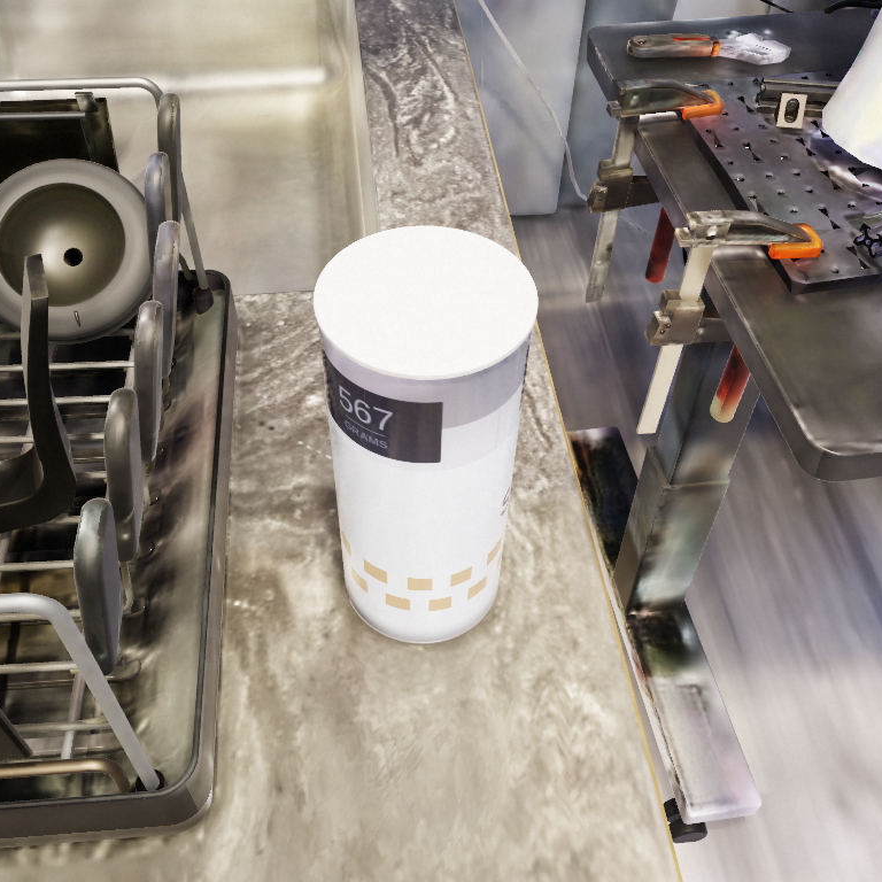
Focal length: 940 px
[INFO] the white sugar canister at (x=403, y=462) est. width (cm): 6.9
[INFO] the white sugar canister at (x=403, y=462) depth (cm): 32.8
